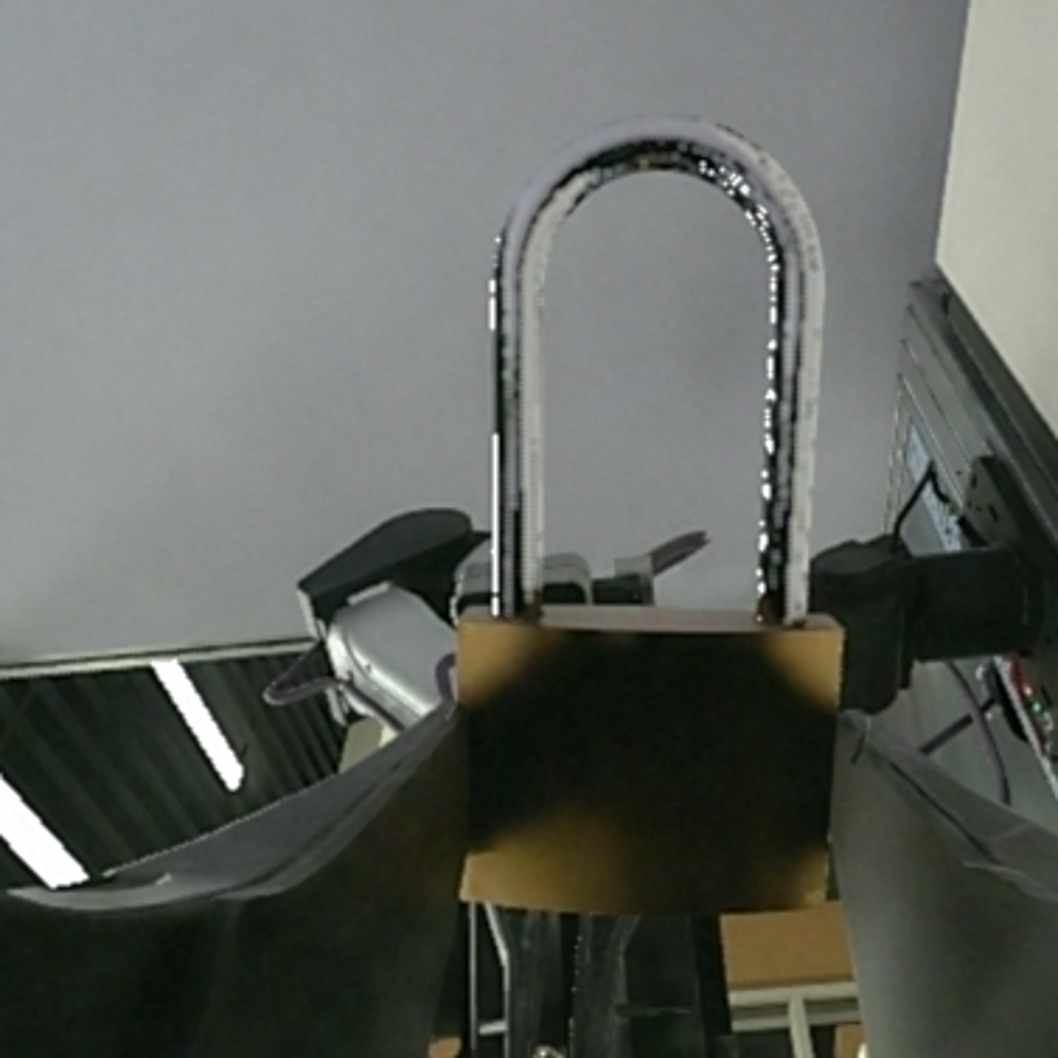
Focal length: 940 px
### How wide is the large brass padlock @ (613,767), for grasping purposes?
Somewhere near 1.8 inches.

### What is the length of the large brass padlock @ (613,767) at its widest or tallest, whichever is longer?
I make the large brass padlock @ (613,767) about 4.5 inches.

### Tell me the distance between the camera and the large brass padlock @ (613,767).
About 5.5 inches from the camera.

